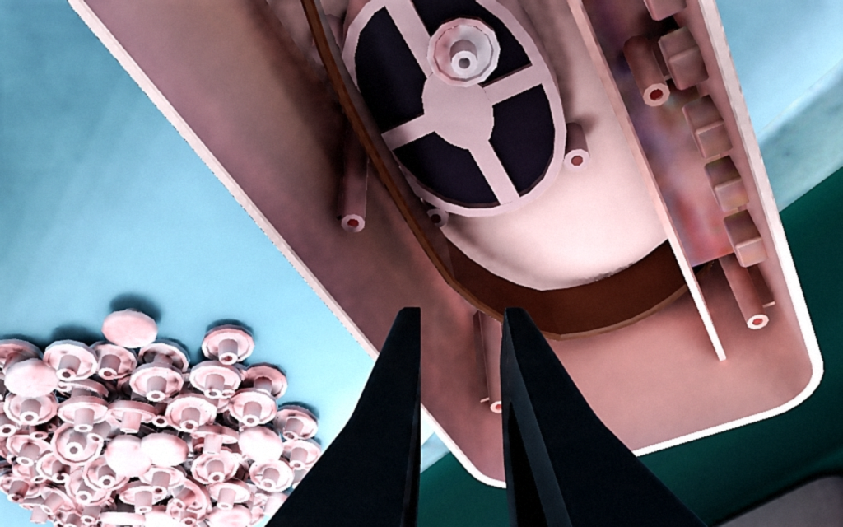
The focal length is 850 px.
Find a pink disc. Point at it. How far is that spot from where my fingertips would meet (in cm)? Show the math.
Where the fingertips would meet: at (461, 332), depth ≈ 14.0 cm
Pink disc: at (295, 425), depth ≈ 28.8 cm
Forward = object depth − fingertip depth = 28.8 − 14.0 = 14.8 cm
Right of the fingertips ≈ -4.9 cm
Down from the fingertips ≈ 4.3 cm
Total distance = √(forward² + right² + down²) = √(14.8² + (-4.9)² + 4.3²) = 16.2 cm
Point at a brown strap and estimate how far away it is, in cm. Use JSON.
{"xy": [612, 305], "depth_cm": 23.7}
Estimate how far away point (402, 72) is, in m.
0.190
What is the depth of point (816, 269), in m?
0.287
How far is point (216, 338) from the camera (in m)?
0.261
